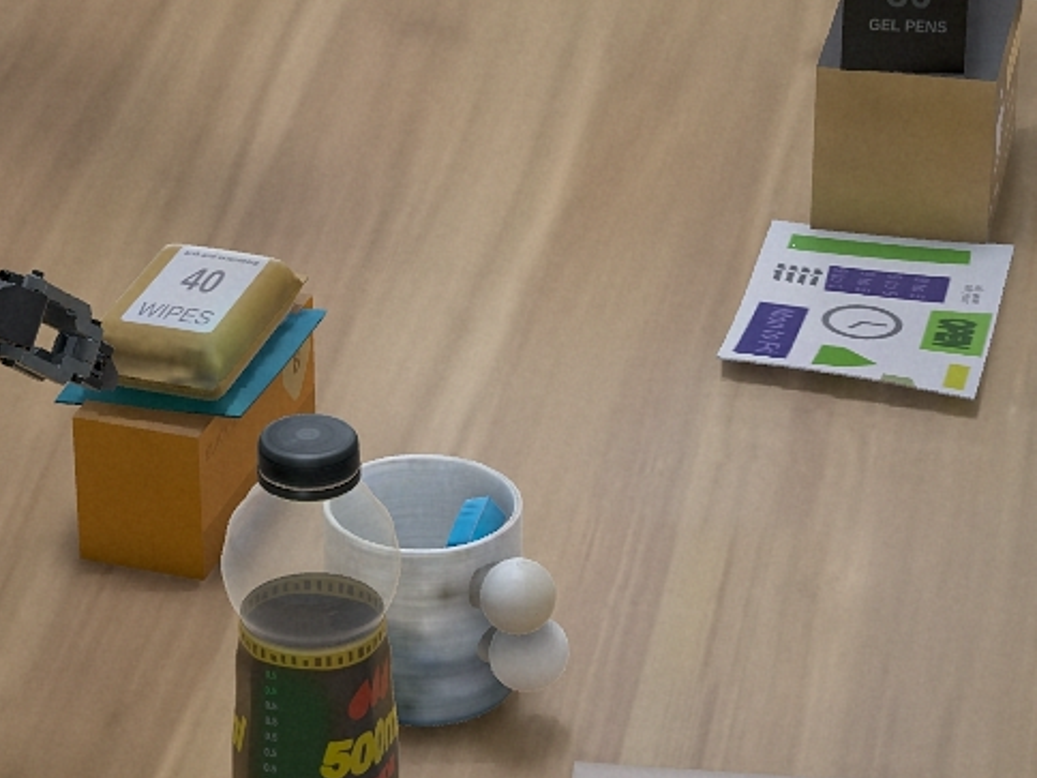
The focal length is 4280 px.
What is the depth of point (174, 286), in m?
2.07
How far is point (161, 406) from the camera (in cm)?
203.6
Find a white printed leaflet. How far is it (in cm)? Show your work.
Position in the image: (930, 296)
Endpoints: (750, 283), (996, 323)
Size in pixels = √((996 - 750)² + (323 - 283)²) = 249 px
True size ≈ 13.5 cm
Distance from the camera = focal length · true size / size in pixels = 4280 · 13.5 / 249 = 232.0 cm
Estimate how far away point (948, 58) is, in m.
2.29
